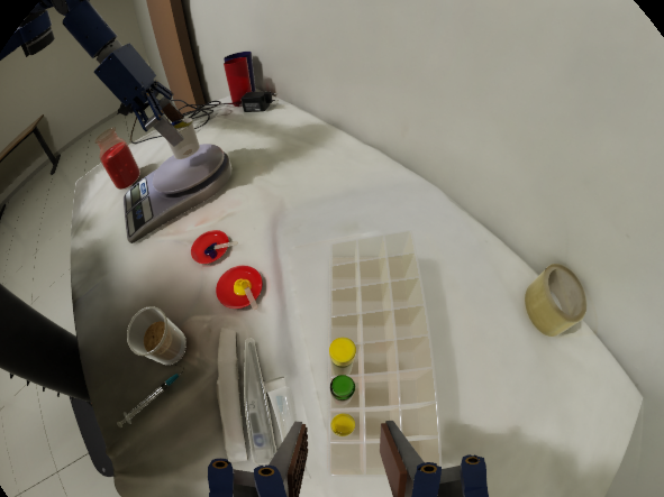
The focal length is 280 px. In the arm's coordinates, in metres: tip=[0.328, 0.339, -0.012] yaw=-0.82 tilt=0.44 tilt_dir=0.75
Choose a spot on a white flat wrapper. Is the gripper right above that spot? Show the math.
White flat wrapper: at (229, 358)
Spot straight below the gripper: (342, 435)
Offset right in the picture ~ -0.122 m
Offset up in the picture ~ 0.074 m
Picture right, in the arm's axes = (cos(yaw), sin(yaw)) = (cos(-0.82), sin(-0.82)) = (0.682, -0.731)
Picture up, in the arm's axes = (-sin(yaw), cos(yaw)) = (0.731, 0.682)
Move = offset right * picture right + offset up * picture up = -0.122 * (0.682, -0.731) + 0.074 * (0.731, 0.682) = (-0.029, 0.140) m
Target = tip + move = (0.328, 0.339) + (-0.029, 0.140) = (0.299, 0.479) m
Distance to move = sqrt((-0.029)**2 + 0.140**2) = 0.143 m
Lined up (within 0.02 m)? 0.143 >= 0.02, so no
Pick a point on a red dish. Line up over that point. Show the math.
Red dish: at (227, 296)
Spot straight below the gripper: (342, 435)
Offset right in the picture ~ -0.140 m
Offset up in the picture ~ 0.153 m
Picture right, in the arm's axes = (cos(yaw), sin(yaw)) = (cos(-0.82), sin(-0.82)) = (0.682, -0.731)
Picture up, in the arm's axes = (-sin(yaw), cos(yaw)) = (0.731, 0.682)
Move = offset right * picture right + offset up * picture up = -0.140 * (0.682, -0.731) + 0.153 * (0.731, 0.682) = (0.016, 0.207) m
Target = tip + move = (0.328, 0.339) + (0.016, 0.207) = (0.344, 0.546) m
Distance to move = sqrt(0.016**2 + 0.207**2) = 0.208 m
Already lined up (within 0.02 m)? 0.208 >= 0.02, so no
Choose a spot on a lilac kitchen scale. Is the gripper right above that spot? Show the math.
Lilac kitchen scale: at (169, 190)
Spot straight below the gripper: (342, 435)
Offset right in the picture ~ -0.282 m
Offset up in the picture ~ 0.325 m
Picture right, in the arm's axes = (cos(yaw), sin(yaw)) = (cos(-0.82), sin(-0.82)) = (0.682, -0.731)
Picture up, in the arm's axes = (-sin(yaw), cos(yaw)) = (0.731, 0.682)
Move = offset right * picture right + offset up * picture up = -0.282 * (0.682, -0.731) + 0.325 * (0.731, 0.682) = (0.045, 0.428) m
Target = tip + move = (0.328, 0.339) + (0.045, 0.428) = (0.373, 0.767) m
Distance to move = sqrt(0.045**2 + 0.428**2) = 0.430 m
Lined up (within 0.02 m)? 0.430 >= 0.02, so no
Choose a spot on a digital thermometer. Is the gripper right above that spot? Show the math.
Digital thermometer: at (257, 408)
Spot straight below the gripper: (342, 435)
Offset right in the picture ~ -0.083 m
Offset up in the picture ~ 0.021 m
Picture right, in the arm's axes = (cos(yaw), sin(yaw)) = (cos(-0.82), sin(-0.82)) = (0.682, -0.731)
Picture up, in the arm's axes = (-sin(yaw), cos(yaw)) = (0.731, 0.682)
Move = offset right * picture right + offset up * picture up = -0.083 * (0.682, -0.731) + 0.021 * (0.731, 0.682) = (-0.041, 0.075) m
Target = tip + move = (0.328, 0.339) + (-0.041, 0.075) = (0.287, 0.414) m
Distance to move = sqrt((-0.041)**2 + 0.075**2) = 0.085 m
Lined up (within 0.02 m)? 0.085 >= 0.02, so no
